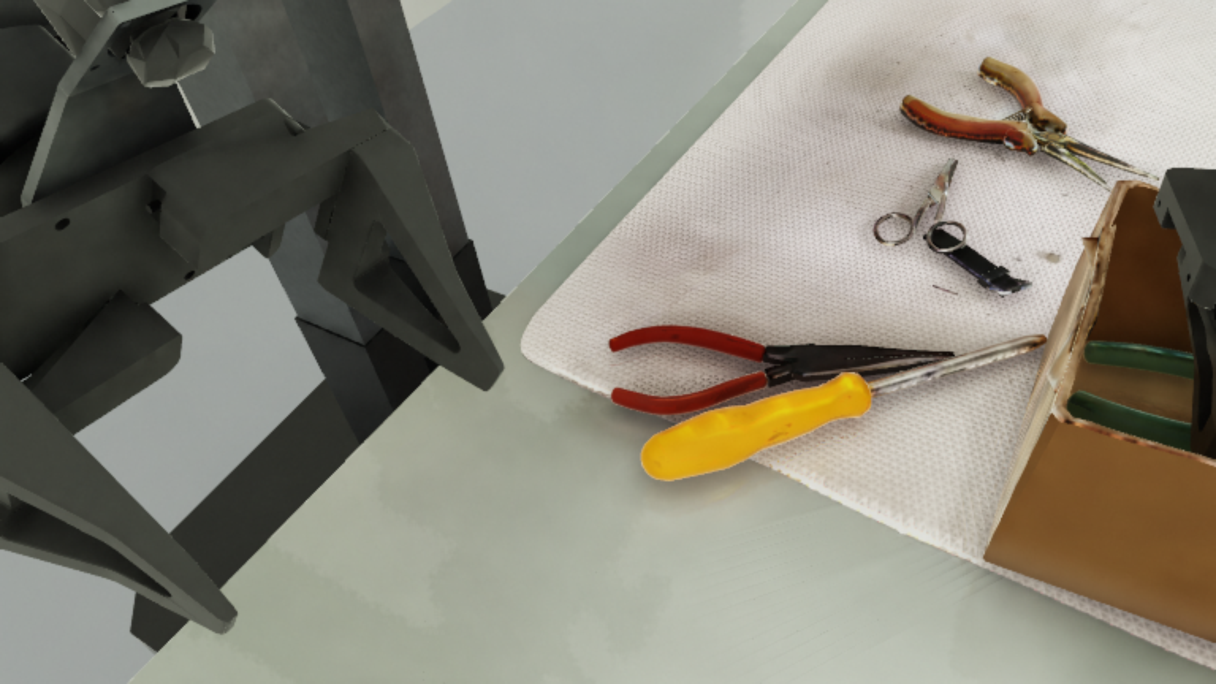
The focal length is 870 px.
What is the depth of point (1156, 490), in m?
0.273
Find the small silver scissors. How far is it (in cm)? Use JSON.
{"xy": [939, 195], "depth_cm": 48.7}
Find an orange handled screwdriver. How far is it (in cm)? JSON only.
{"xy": [710, 450], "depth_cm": 36.6}
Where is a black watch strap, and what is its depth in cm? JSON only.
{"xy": [1001, 284], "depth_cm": 43.4}
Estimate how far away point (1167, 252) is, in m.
0.358
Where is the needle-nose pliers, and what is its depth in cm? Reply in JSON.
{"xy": [944, 122], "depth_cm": 52.3}
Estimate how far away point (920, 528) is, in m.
0.354
